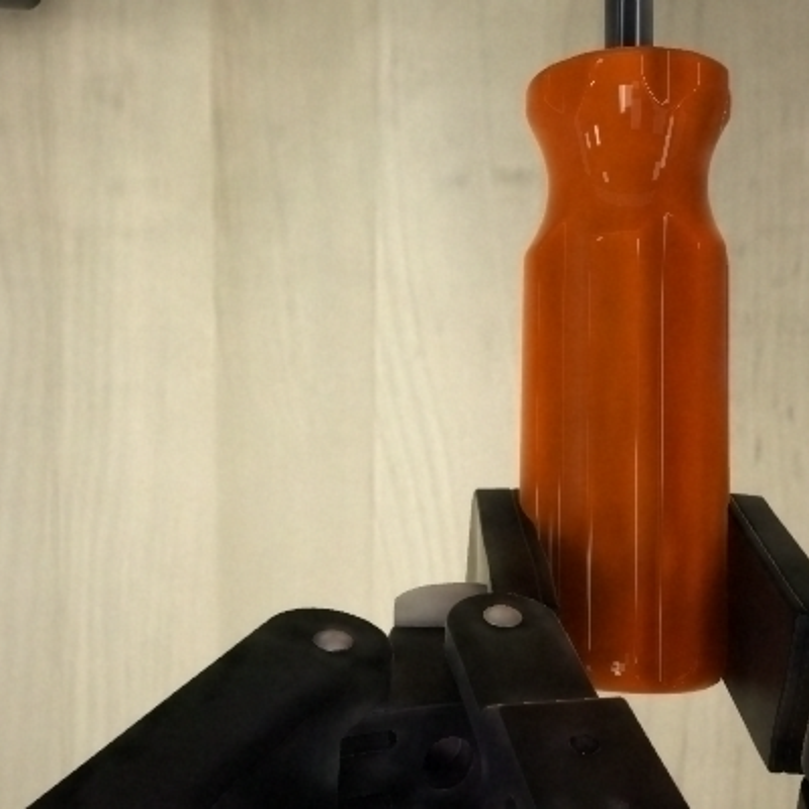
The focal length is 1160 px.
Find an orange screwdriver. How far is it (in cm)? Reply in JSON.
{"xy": [611, 454], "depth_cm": 14.8}
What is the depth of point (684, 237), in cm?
15.2
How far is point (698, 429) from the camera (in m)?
0.149
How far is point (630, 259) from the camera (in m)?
0.150
